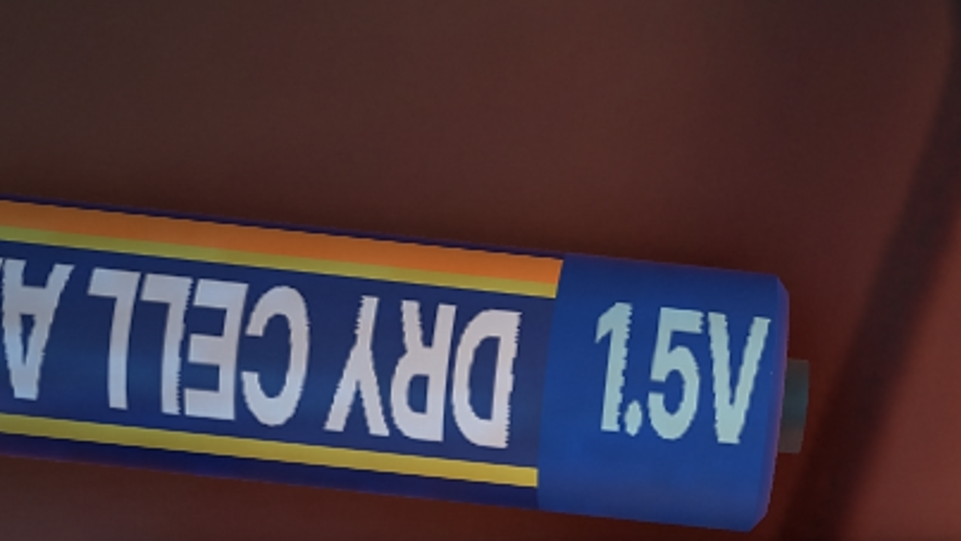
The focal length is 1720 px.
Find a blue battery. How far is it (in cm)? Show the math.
Pixel: (549, 349)
Edges: (360, 492), (386, 233)
Size in the image = sqrt((386 - 360)^2 + (492 - 233)^2) = 260 px
True size ≈ 1.3 cm
Depth = focal length * true size / size in the image = 1720 * 1.3 / 260 = 8.6 cm
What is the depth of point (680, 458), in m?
0.085
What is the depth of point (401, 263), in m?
0.087
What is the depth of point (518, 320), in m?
0.085
